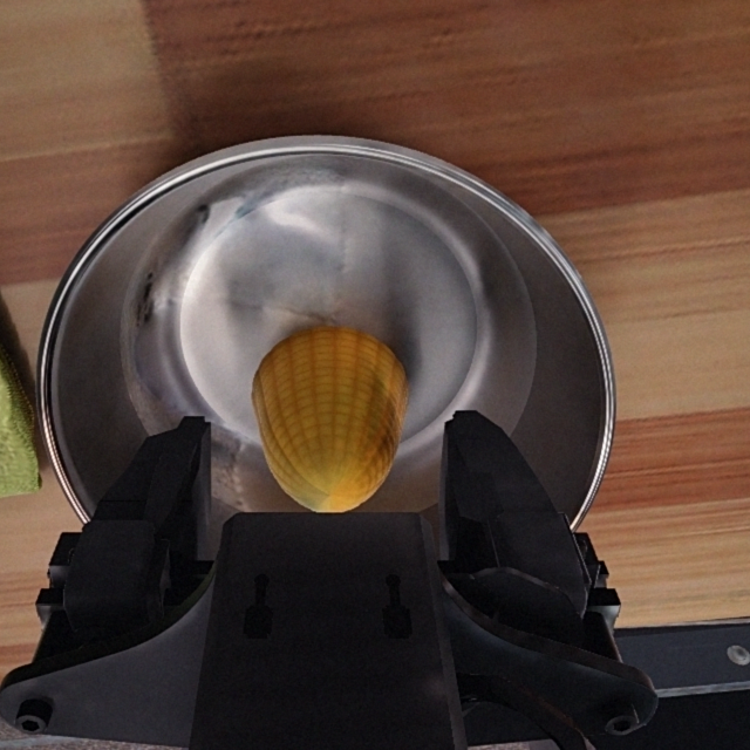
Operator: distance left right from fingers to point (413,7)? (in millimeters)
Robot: It comes to 18 mm to the right.
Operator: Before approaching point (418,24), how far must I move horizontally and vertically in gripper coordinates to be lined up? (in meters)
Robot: It's 0.019 m to the right and 0.082 m up in the gripper's frame.
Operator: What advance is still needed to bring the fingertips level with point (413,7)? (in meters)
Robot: 0.039 m more.
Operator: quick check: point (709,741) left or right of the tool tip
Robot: That's right.
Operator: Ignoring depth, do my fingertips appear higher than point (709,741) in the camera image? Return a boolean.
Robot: True.
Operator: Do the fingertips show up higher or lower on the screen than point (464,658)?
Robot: The fingertips are higher in the image.
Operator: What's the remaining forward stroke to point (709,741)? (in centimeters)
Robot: Roughly 15.8 cm ahead of the tips.
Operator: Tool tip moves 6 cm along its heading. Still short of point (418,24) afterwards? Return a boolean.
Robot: false
